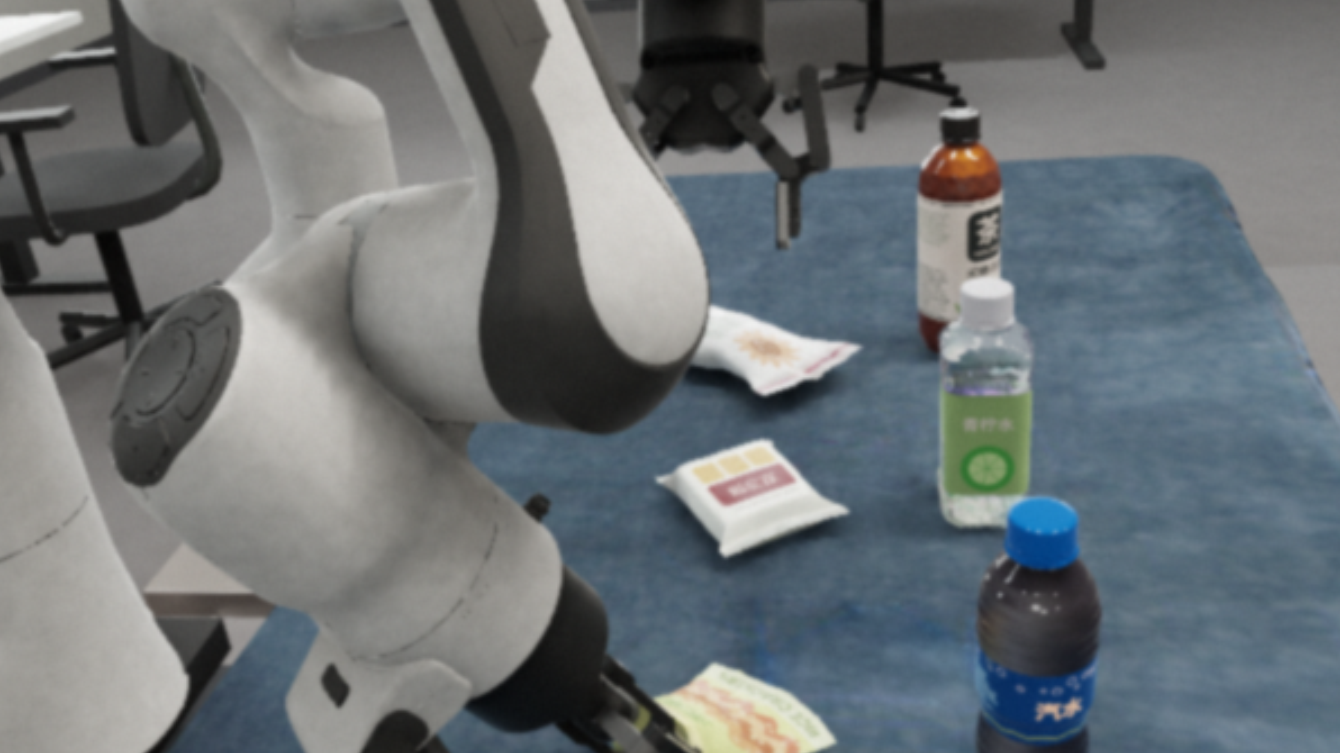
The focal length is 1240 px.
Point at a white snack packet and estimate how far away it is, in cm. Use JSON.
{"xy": [761, 493], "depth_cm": 83.6}
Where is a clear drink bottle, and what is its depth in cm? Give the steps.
Position in the image: (990, 439)
Edges: (939, 424), (1031, 424)
Span in the image = 1031 - 939 = 92 px
Physical span: about 5.7 cm
Depth = focal length * physical span / span in the image = 1240 * 5.7 / 92 = 76.8 cm
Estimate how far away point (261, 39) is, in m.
0.98
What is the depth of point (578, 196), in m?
0.41
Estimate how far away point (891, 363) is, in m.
1.05
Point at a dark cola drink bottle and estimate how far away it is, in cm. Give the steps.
Position in the image: (1048, 648)
Edges: (975, 679), (1094, 688)
Span in the image = sqrt((1094 - 975)^2 + (688 - 679)^2) = 119 px
Physical span: about 5.3 cm
Depth = focal length * physical span / span in the image = 1240 * 5.3 / 119 = 55.2 cm
